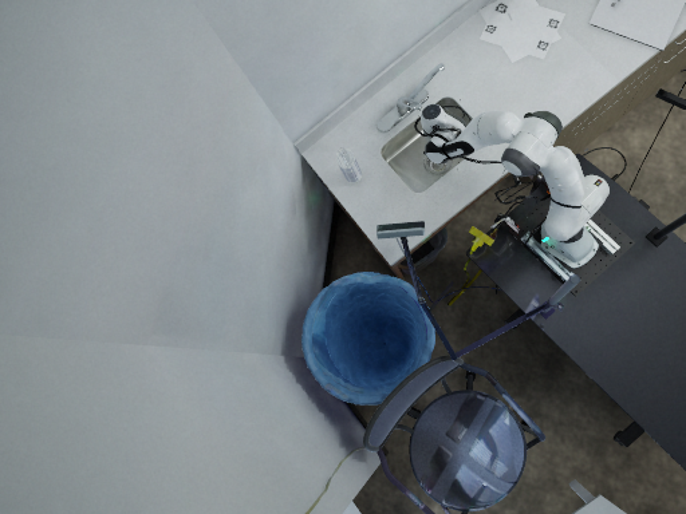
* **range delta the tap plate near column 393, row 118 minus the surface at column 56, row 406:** 1.44m.
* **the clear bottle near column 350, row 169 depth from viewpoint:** 2.20m.
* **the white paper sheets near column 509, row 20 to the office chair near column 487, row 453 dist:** 1.82m.
